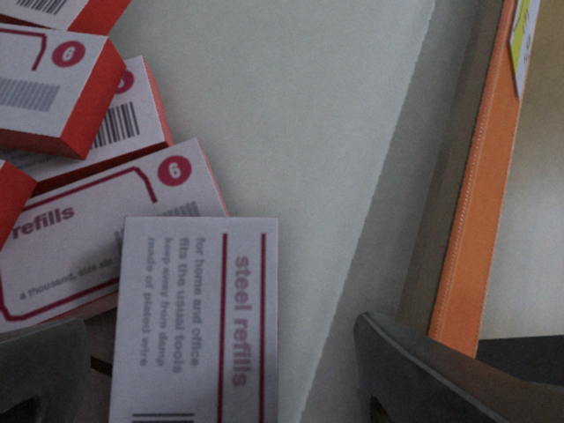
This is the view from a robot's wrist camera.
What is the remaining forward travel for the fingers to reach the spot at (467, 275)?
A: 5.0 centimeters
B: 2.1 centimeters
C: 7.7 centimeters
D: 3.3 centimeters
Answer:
D
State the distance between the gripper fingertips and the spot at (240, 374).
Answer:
1.4 centimeters
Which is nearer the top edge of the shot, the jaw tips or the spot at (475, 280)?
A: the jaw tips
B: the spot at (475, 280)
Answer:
B
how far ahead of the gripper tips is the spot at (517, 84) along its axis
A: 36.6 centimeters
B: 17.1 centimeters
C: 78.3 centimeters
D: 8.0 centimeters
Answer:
D
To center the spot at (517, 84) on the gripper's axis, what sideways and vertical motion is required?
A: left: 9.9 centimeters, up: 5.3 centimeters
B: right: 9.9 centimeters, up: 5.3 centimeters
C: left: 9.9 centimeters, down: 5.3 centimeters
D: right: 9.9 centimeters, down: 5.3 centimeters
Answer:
B
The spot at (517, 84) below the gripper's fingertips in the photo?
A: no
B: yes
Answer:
A
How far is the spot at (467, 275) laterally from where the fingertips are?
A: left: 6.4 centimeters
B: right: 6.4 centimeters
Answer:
B
